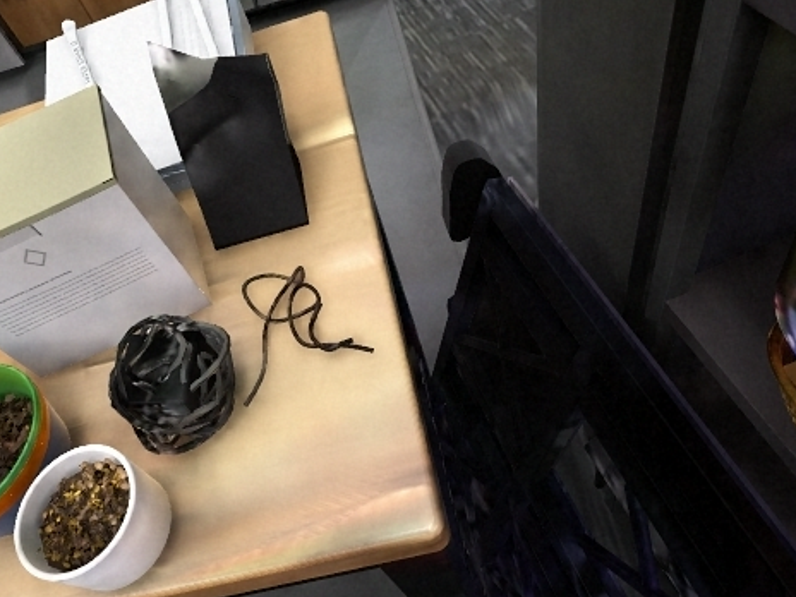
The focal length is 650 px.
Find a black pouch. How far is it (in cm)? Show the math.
Position in the image: (265, 201)
Edge pixels: (210, 58), (261, 238)
Size in the image = √((261 - 210)² + (238 - 58)²) = 187 px
Actual size ≈ 15.9 cm
Distance = focal length × actual size / size in the image = 650 × 15.9 / 187 = 55.3 cm
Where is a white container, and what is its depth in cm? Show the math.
Position in the image: (126, 548)
Edge pixels: (29, 489), (159, 554)
Size in the image = √((159 - 29)² + (554 - 489)²) = 145 px
Actual size ≈ 9.2 cm
Distance = focal length × actual size / size in the image = 650 × 9.2 / 145 = 41.2 cm
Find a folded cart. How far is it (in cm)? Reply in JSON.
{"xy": [537, 359], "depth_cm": 81.3}
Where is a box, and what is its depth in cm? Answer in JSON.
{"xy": [40, 256], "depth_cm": 44.6}
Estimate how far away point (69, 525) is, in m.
0.407
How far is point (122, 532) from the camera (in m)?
0.382
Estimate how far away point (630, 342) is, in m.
0.676
